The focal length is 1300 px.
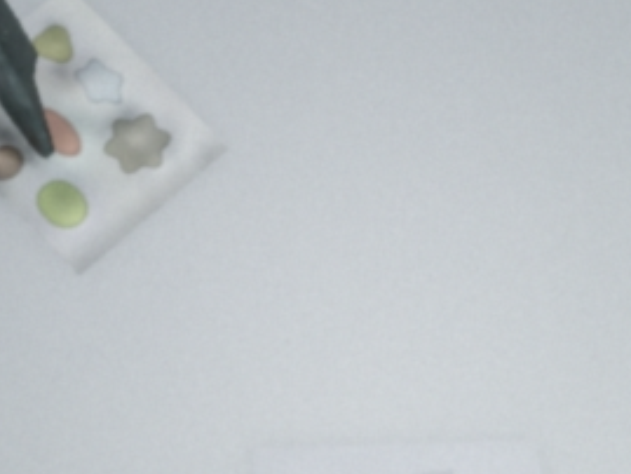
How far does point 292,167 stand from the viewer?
18.27 inches

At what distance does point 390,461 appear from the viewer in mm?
433

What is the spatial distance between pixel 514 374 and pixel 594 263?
5.5cm

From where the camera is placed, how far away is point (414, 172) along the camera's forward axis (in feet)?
1.556

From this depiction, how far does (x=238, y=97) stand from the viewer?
18.44 inches

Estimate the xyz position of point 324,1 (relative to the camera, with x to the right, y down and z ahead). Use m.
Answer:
(0.004, -0.087, 0.489)

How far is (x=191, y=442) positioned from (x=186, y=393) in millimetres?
17

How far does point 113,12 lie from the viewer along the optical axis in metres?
0.468

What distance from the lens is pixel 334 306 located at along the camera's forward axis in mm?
450

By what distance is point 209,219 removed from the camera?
45.1 centimetres

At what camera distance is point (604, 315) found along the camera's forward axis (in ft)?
1.550

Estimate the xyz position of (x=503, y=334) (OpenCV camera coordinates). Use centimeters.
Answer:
(6.7, 3.5, 46.1)

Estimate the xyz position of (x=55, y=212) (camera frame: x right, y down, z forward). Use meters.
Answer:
(-0.087, -0.008, 0.437)

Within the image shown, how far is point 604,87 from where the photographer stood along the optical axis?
0.505 m
